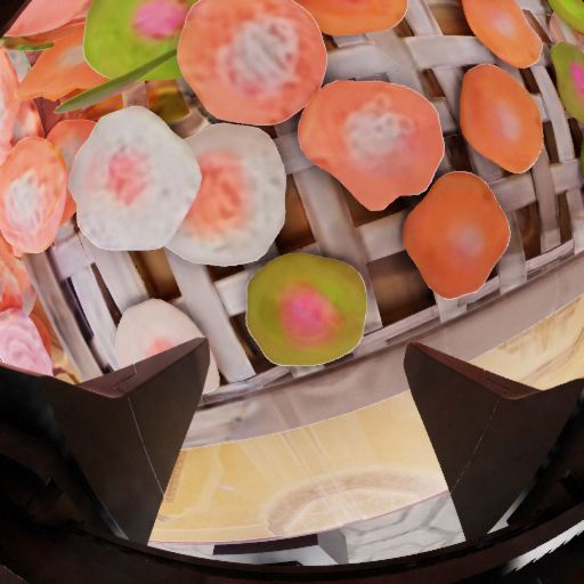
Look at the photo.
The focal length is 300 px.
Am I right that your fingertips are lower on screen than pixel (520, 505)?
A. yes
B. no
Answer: B.
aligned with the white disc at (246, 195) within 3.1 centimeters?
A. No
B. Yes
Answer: A.
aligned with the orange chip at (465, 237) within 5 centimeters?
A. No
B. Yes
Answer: A.
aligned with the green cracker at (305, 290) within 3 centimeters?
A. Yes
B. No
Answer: A.
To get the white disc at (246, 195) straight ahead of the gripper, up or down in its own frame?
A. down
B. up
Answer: B.
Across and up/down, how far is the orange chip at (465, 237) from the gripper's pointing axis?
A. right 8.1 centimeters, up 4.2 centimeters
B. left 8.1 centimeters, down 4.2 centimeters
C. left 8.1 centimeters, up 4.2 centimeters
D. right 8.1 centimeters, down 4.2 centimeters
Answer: A.
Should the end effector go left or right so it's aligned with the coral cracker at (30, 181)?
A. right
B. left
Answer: B.
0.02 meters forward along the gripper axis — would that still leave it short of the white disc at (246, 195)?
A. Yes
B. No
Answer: A.
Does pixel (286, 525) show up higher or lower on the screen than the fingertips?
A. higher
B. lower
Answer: B.
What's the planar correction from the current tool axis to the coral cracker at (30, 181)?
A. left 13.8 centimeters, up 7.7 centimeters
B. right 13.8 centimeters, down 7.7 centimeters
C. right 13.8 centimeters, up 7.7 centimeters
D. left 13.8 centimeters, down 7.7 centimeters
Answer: A.
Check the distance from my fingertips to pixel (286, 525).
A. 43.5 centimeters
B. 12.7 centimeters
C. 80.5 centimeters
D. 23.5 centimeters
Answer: D.
